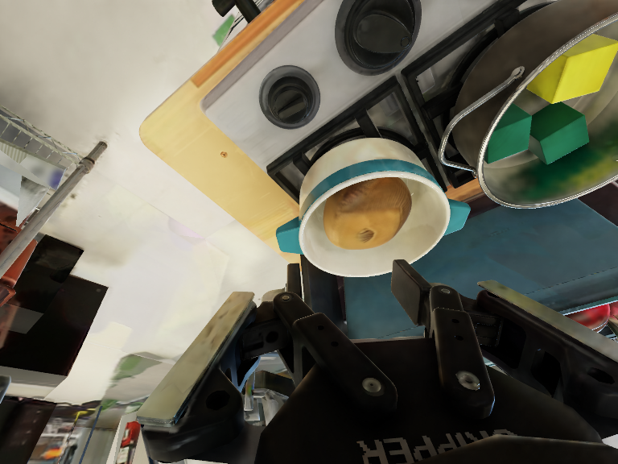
Query: What distance separates point (545, 324) from the camera? A rough figure will do.
Result: 10 centimetres
Query: Next: the stove knob seen at (298, 105) or point (211, 463), which is closer to the camera?
Result: point (211, 463)
Query: nearer the camera? point (125, 72) or point (144, 405)
Result: point (144, 405)
Query: Estimate the camera's range to point (81, 272). A rough figure will do.
Result: 131 centimetres
